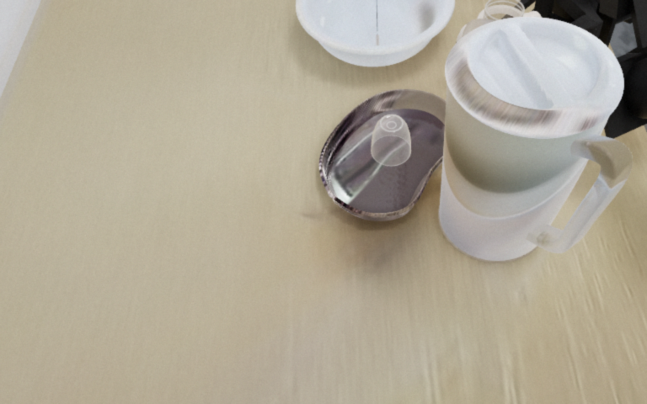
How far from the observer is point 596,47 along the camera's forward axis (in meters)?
0.474

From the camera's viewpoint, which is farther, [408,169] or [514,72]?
[408,169]

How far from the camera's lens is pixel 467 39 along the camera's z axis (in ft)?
1.618

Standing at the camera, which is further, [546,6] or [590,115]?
[546,6]

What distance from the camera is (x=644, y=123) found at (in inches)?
23.23

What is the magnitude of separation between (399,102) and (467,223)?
223 mm

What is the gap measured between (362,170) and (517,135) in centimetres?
27.2

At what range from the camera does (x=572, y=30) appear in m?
0.488

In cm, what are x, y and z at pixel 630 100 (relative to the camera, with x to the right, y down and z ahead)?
(28.6, -9.4, 57.1)

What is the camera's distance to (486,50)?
49.9cm

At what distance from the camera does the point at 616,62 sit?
1.550 feet

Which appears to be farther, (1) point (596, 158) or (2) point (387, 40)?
(2) point (387, 40)

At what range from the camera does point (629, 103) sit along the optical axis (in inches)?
22.60

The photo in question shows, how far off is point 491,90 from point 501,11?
0.287 meters

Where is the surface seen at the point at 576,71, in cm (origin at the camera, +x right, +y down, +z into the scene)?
(19.8, -10.2, 47.9)

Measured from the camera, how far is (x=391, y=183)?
2.233 ft

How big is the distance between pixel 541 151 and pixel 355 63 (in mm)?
367
